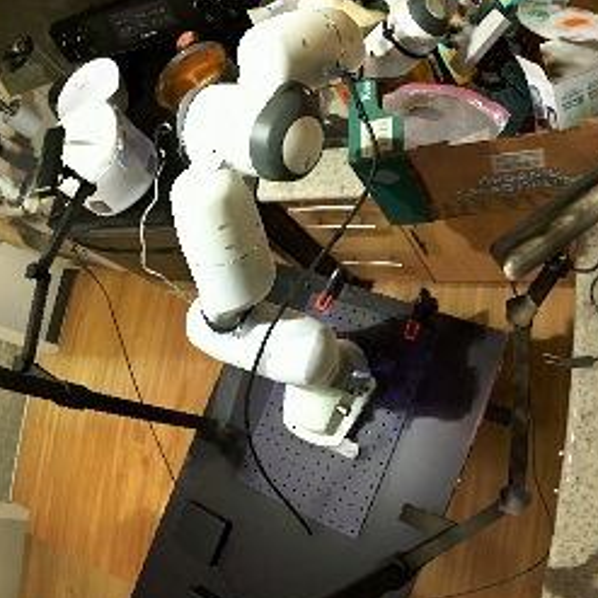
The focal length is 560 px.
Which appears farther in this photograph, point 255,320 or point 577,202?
point 255,320

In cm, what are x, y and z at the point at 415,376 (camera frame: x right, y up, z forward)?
(23.3, -15.8, 110.3)

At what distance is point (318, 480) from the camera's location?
3.690ft

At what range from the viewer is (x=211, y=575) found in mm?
1167

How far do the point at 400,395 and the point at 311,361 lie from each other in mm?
397

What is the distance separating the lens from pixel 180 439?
232.5 centimetres

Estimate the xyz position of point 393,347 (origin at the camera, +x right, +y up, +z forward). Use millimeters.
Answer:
(194, -101, 1140)

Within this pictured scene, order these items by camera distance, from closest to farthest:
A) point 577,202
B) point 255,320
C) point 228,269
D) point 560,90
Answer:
point 577,202 < point 228,269 < point 255,320 < point 560,90

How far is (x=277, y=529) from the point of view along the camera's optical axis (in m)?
1.139

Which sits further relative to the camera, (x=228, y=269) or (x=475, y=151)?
(x=475, y=151)

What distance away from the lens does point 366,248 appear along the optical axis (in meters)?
1.718

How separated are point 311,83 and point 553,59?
475mm

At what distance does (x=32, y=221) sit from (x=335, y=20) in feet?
5.857

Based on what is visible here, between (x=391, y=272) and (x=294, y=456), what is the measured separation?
921 millimetres

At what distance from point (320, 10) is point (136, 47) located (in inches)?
45.18

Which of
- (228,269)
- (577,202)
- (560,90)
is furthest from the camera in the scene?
(560,90)

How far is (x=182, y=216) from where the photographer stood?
0.653 metres

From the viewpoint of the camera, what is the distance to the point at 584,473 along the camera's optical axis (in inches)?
35.93

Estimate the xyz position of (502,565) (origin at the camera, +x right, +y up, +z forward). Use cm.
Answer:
(66.9, -91.3, 165.6)

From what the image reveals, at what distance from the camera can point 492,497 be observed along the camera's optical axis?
174.2cm

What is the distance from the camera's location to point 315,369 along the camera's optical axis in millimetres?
778

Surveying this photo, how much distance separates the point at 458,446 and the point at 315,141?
2.279 feet
